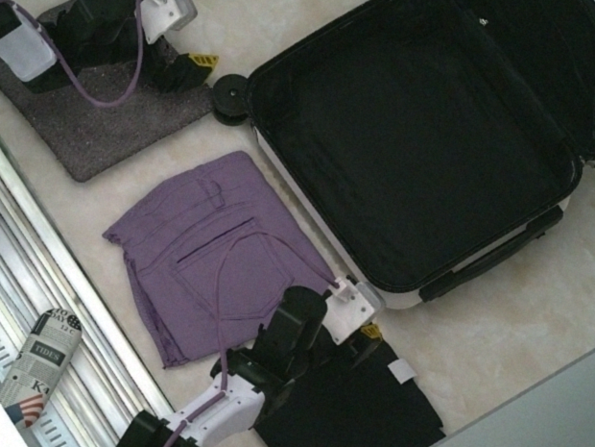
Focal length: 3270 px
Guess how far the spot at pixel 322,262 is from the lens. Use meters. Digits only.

4.25

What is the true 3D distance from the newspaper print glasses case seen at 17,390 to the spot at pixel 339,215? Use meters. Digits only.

0.48

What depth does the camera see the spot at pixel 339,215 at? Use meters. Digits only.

4.26

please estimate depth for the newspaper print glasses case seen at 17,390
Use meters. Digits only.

4.14

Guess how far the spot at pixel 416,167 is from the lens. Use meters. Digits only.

4.29

